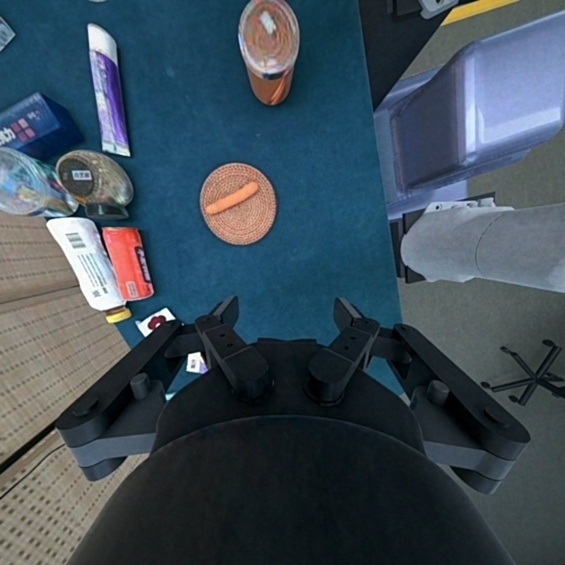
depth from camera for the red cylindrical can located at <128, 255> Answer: 33.1 cm
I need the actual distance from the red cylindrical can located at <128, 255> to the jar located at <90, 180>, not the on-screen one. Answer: 13.0 cm
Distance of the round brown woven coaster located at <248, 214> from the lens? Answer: 35.9 cm
